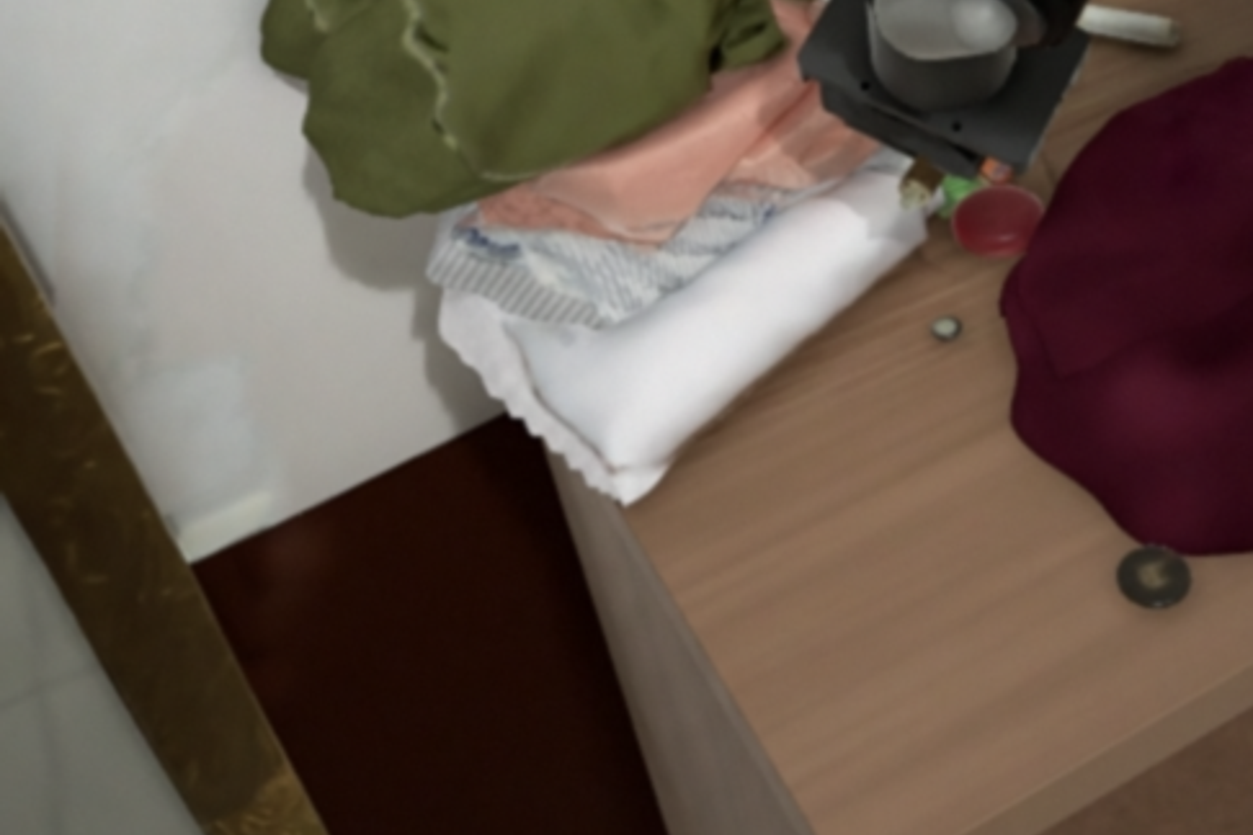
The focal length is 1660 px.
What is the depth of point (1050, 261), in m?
0.786
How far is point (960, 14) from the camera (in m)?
0.541
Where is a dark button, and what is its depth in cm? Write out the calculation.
Location: (1140, 568)
Edges: (1117, 577), (1190, 577)
Span in pixels = 1190 - 1117 = 73 px
Real span ≈ 2.9 cm
Distance from the camera = focal length · real span / span in pixels = 1660 · 2.9 / 73 = 65.9 cm
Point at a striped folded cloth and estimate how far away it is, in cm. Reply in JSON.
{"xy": [617, 279], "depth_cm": 73.7}
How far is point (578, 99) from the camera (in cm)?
70.6
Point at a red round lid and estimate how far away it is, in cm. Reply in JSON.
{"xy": [991, 222], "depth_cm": 82.7}
